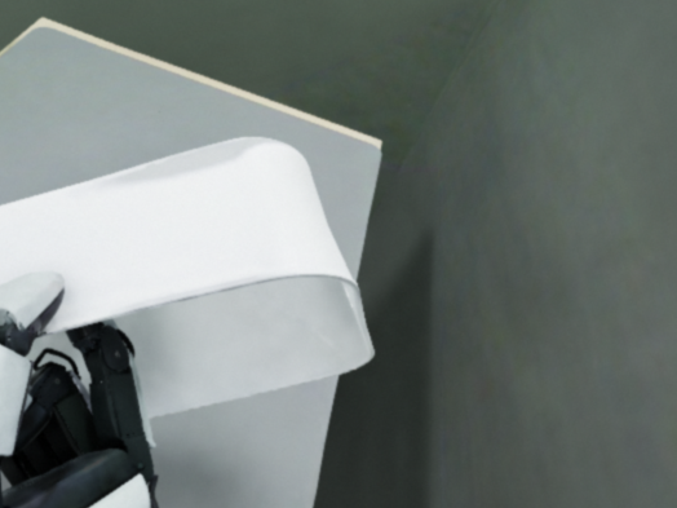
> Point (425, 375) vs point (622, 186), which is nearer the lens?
point (622, 186)
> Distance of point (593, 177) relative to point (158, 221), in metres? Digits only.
0.522
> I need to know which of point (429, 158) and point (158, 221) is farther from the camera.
point (429, 158)
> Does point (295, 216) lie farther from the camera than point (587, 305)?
no
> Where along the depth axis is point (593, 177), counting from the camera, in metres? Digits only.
0.672
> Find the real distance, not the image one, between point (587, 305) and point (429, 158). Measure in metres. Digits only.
0.709
